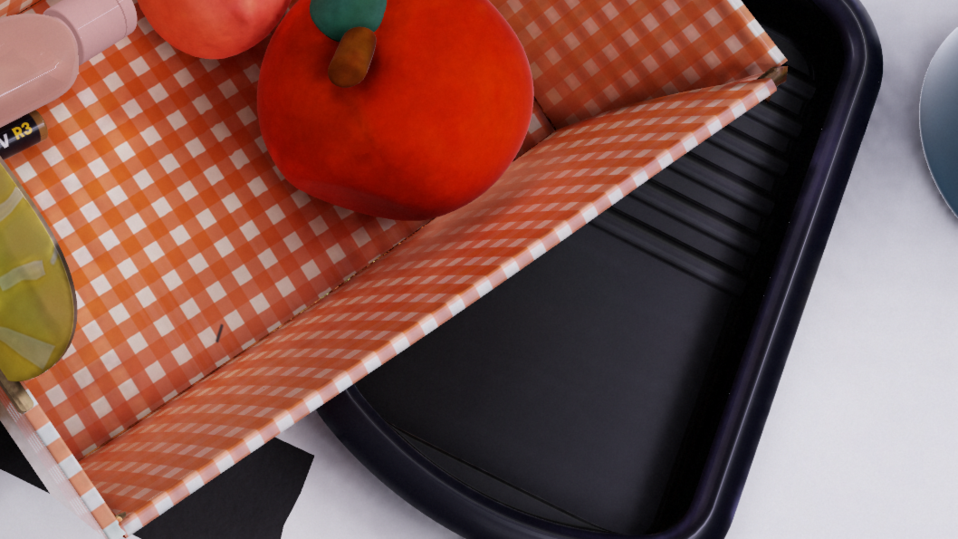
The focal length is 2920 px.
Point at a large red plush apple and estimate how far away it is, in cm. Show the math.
Pixel: (415, 49)
Edges: (268, 46), (526, 132)
Span in pixels = √((526 - 268)² + (132 - 46)²) = 272 px
Physical span ≈ 8.4 cm
Depth = focal length · physical span / span in pixels = 2920 · 8.4 / 272 = 90.2 cm
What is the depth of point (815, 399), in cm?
100.3
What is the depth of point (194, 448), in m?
0.814
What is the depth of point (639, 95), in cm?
94.5
